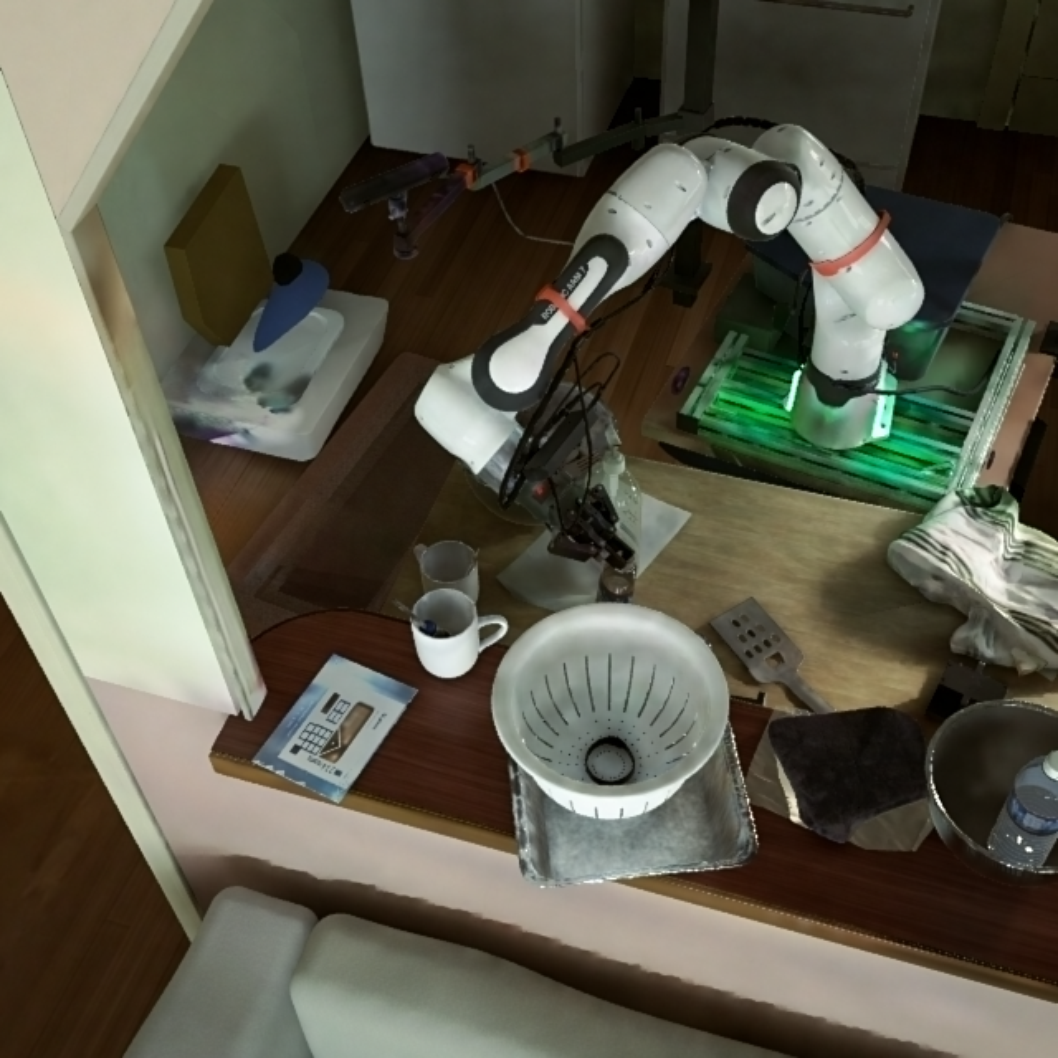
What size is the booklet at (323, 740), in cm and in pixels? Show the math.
True span: about 17.9 cm
Edges: (295, 781), (373, 671)
Span in the image = sqrt((373 - 295)^2 + (781 - 671)^2) = 135 px
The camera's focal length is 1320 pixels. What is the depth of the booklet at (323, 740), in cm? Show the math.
Depth = focal length * true span / span in the image = 1320 * 17.9 / 135 = 175.0 cm
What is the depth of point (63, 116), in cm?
102.9
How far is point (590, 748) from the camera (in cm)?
159.6
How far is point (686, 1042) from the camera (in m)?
1.776
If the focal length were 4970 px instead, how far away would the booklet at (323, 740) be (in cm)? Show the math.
Depth = focal length * true span / span in the image = 4970 * 17.9 / 135 = 659.0 cm
